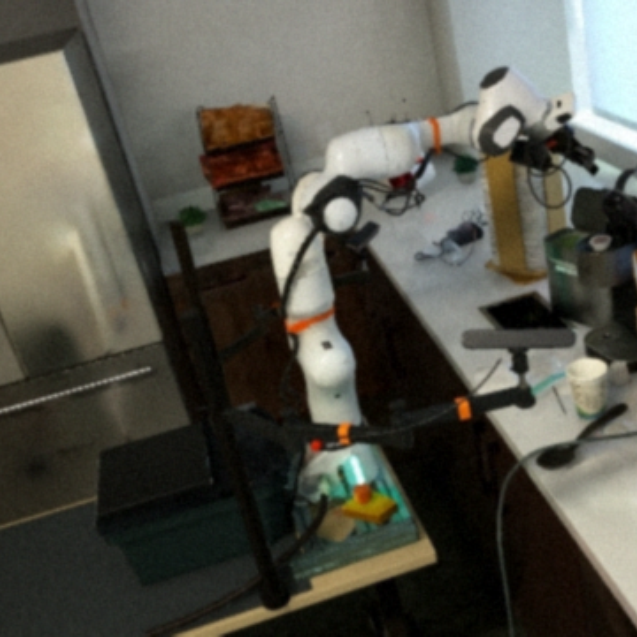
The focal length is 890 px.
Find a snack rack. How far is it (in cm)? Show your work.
Location: (239, 172)
Endpoints: (233, 106), (256, 222)
Apparent size = √((256 − 233)² + (222 − 106)²) = 118 px
Real size ≈ 48.5 cm
Distance = focal length × real size ÷ apparent size = 890 × 48.5 ÷ 118 = 365.8 cm
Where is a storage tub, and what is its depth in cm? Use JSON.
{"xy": [156, 560], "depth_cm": 189.6}
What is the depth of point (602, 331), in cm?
223.4
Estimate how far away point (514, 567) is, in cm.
238.1
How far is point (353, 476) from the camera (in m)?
2.007
